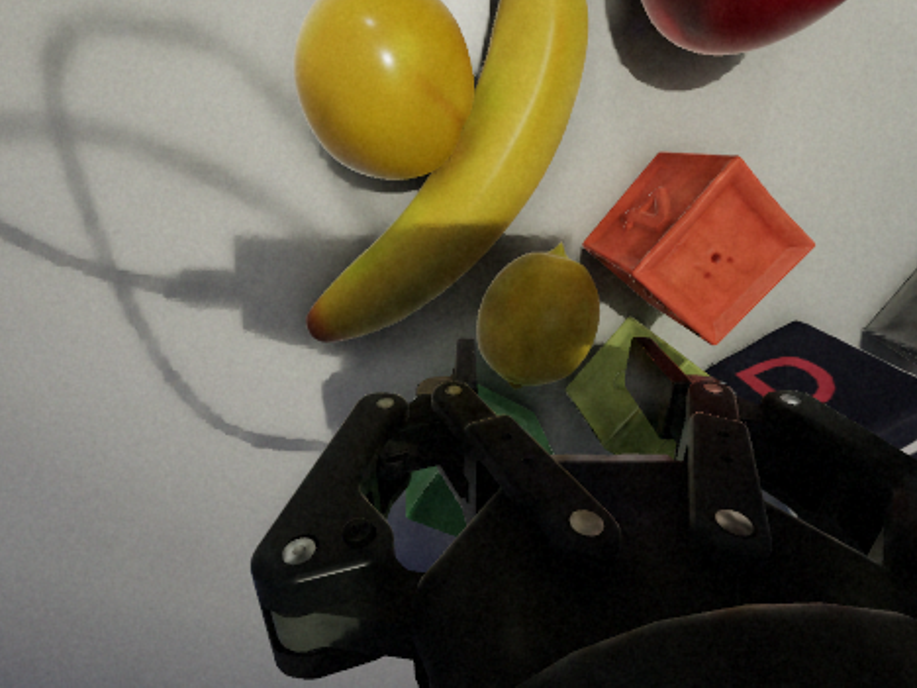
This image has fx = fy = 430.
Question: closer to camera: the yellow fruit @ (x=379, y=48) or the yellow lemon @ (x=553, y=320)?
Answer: the yellow fruit

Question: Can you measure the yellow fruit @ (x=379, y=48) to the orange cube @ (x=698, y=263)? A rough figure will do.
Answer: 5 inches

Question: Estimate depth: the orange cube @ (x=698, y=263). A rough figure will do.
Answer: 7 inches

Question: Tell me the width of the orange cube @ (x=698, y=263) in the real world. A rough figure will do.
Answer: 3 inches

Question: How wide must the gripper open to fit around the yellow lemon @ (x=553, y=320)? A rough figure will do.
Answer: 2 inches

